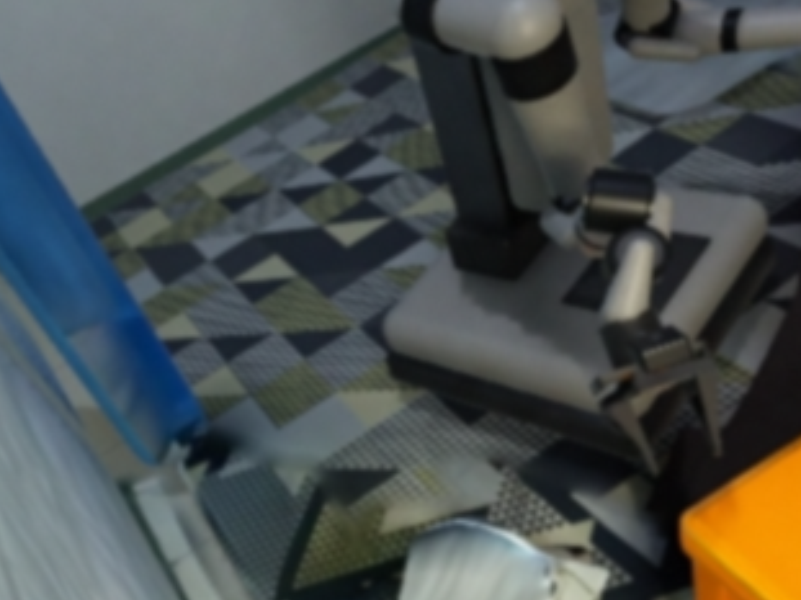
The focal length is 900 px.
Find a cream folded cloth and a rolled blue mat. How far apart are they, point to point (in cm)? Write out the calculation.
Cream folded cloth: at (508, 598), depth ≈ 117.7 cm
Rolled blue mat: at (63, 279), depth ≈ 144.9 cm
Gap across the image ≈ 78.4 cm
Depth gap = 144.9 - 117.7 = 27.2 cm
Straight-line distance = sqrt(gap across the image^2 + depth gap^2) = sqrt(78.4^2 + 27.2^2) = 83.0 cm
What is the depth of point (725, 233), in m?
1.41
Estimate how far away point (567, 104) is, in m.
1.04
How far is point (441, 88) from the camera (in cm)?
133.3
